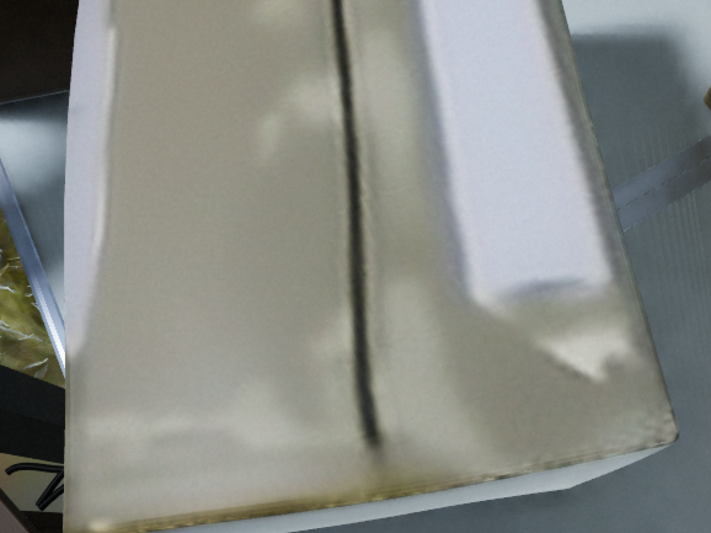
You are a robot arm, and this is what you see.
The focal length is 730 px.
[request] What's the distance to point (604, 88) from the camera position?
A. 21 cm
B. 90 cm
C. 34 cm
D. 55 cm
[reply] C
[request] Depth difference? point (538, 88) vs. point (224, 475). (in centimetres) Round it.
[reply] 2 cm
[request] What depth does the camera see point (365, 464) at?
A. 15 cm
B. 4 cm
C. 7 cm
D. 29 cm
[reply] A
[request] What depth would a depth sensor at the camera report for the cardboard box at (363, 318)?
A. 27 cm
B. 16 cm
[reply] B
